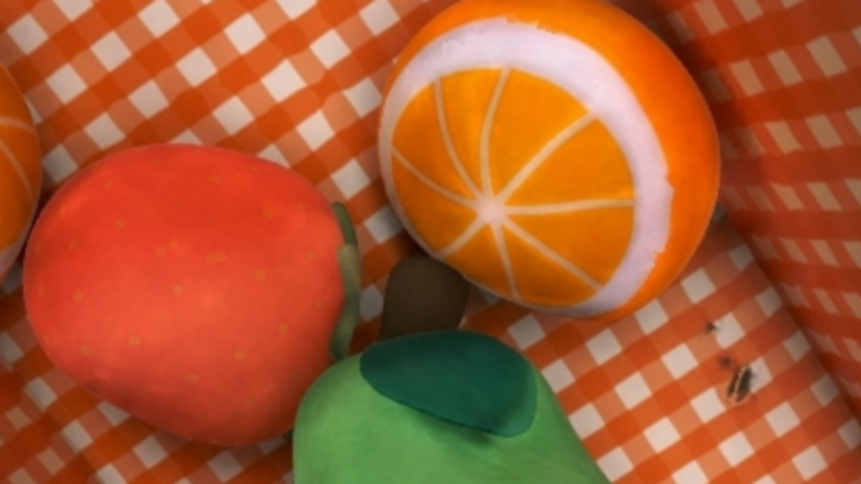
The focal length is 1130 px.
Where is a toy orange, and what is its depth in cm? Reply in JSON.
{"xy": [497, 139], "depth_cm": 16.5}
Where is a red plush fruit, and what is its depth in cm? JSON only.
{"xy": [190, 243], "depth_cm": 16.8}
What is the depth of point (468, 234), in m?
0.18
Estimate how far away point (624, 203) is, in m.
0.17
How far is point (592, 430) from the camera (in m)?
0.22
